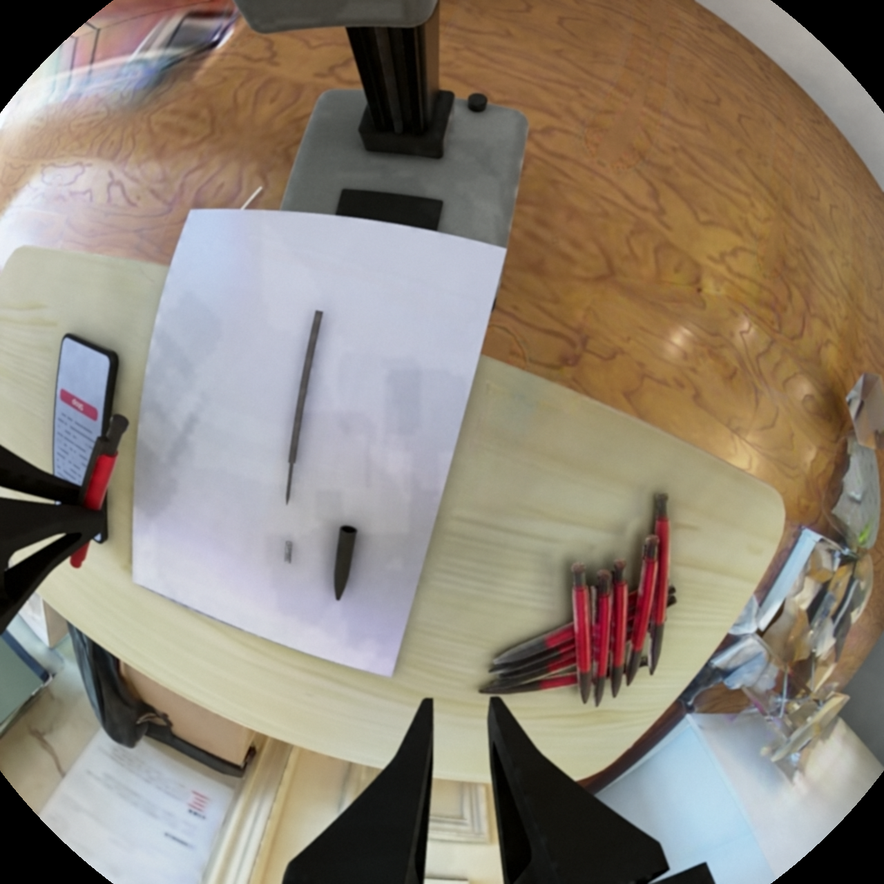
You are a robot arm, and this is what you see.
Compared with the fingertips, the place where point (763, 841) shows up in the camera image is lower.
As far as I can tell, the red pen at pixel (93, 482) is 111 mm from the camera.
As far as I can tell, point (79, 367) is 183 mm from the camera.
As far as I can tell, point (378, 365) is 195 mm from the camera.
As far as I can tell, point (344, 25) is 171 mm from the camera.
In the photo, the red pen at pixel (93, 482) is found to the left of the gripper.
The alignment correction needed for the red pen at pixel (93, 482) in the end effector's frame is 152 mm to the left and 66 mm up.
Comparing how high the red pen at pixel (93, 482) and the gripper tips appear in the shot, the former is higher.
